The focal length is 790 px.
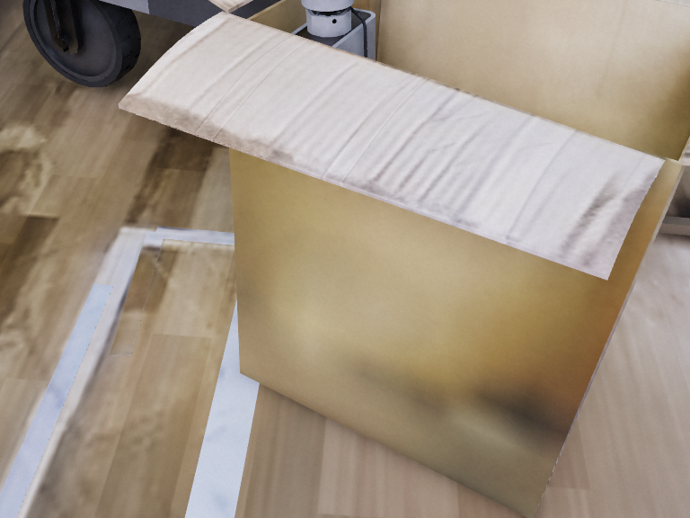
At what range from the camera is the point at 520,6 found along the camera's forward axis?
68.7 centimetres

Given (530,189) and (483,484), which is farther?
(483,484)

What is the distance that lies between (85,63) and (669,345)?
865 mm

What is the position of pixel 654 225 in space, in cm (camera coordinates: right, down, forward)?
(18.8, -2.0, 47.3)

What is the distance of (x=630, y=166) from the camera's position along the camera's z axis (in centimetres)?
43.4

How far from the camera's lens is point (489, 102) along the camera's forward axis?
480mm

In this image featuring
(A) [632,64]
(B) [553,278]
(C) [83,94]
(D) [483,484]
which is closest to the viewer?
(B) [553,278]

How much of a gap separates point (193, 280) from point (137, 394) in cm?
16.7

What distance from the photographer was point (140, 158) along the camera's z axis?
3.536 ft

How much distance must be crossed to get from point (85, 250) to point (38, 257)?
5.2 cm

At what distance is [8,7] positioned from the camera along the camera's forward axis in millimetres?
1272

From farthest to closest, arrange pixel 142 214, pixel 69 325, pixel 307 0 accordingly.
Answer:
pixel 142 214, pixel 69 325, pixel 307 0

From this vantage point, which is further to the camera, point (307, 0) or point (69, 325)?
point (69, 325)

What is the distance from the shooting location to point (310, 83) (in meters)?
0.484

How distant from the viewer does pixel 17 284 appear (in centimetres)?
89.2

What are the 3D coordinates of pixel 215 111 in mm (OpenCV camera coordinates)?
(-77, -87, 470)

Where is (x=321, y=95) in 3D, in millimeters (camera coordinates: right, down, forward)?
(-14, -98, 476)

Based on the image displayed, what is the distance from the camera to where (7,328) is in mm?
844

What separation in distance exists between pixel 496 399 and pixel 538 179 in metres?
0.269

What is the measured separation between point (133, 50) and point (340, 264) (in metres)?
0.624

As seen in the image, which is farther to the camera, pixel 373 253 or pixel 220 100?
pixel 373 253

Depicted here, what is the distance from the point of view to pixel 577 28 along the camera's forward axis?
0.674 meters

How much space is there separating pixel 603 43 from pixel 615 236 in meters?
0.339
